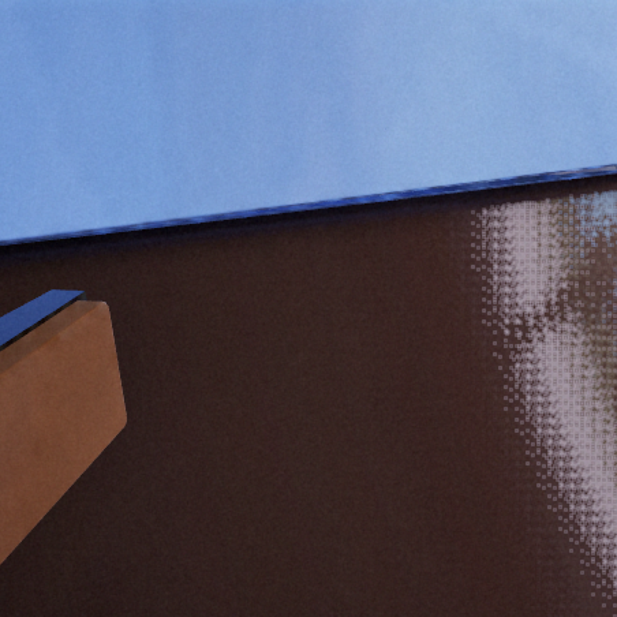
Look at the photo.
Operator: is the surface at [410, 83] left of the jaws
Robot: yes
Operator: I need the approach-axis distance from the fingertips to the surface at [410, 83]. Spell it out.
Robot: thirteen centimetres
